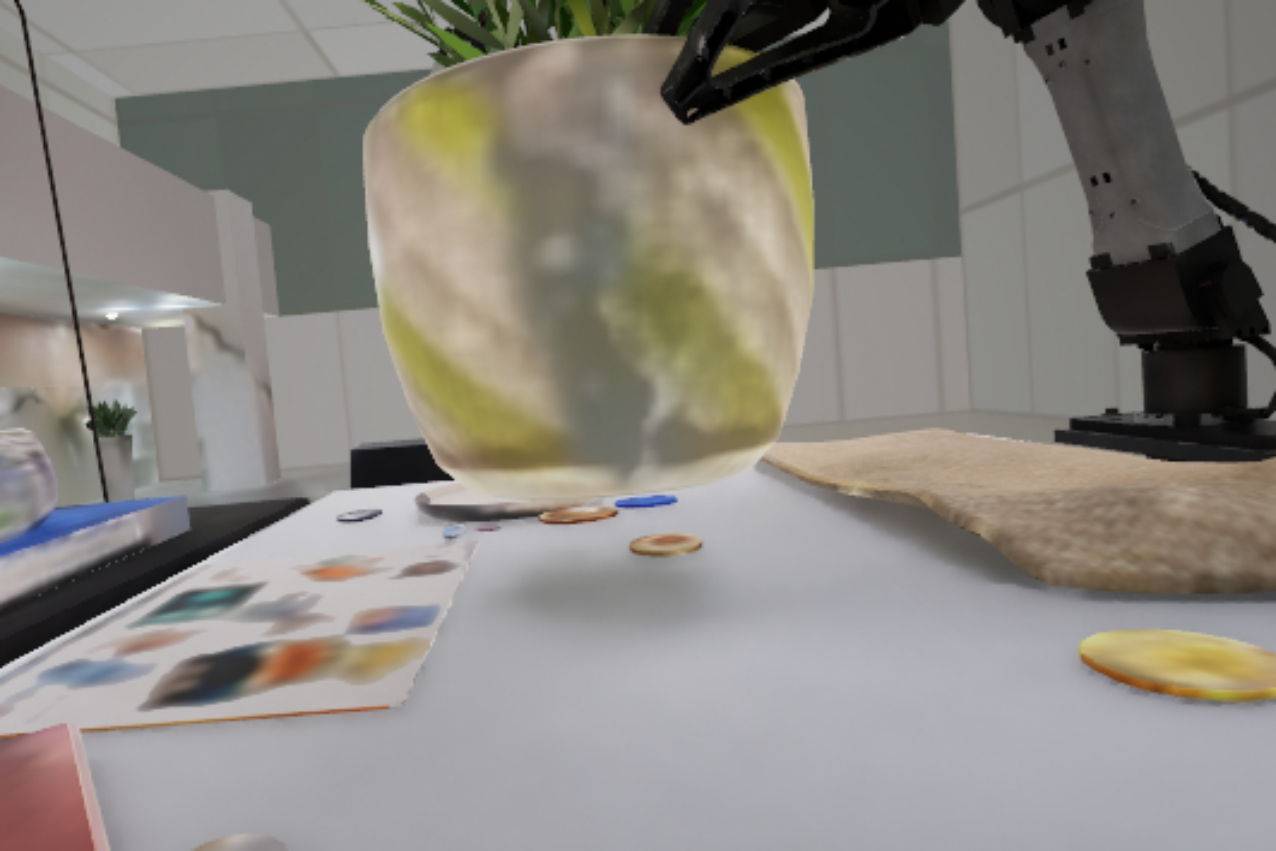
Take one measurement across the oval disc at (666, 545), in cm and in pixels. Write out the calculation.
Actual size ~ 3.6 cm
Endpoints: (629, 545), (701, 545)
Apparent size = 701 - 629 = 72 px
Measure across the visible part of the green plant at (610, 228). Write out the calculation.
Actual size ~ 16.0 cm
Endpoints: (370, 251), (814, 210)
Apparent size = sqrt((814 - 370)**2 + (251 - 210)**2) = 446 px
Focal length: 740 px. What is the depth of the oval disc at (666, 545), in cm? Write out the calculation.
Distance from the camera = focal length * actual size / apparent size = 740 * 3.6 / 72 = 37.0 cm
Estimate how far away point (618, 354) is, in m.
0.23
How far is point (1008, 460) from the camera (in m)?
0.47
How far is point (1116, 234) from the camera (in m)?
0.56
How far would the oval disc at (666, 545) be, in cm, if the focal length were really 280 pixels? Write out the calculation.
Distance from the camera = focal length * actual size / apparent size = 280 * 3.6 / 72 = 14.0 cm
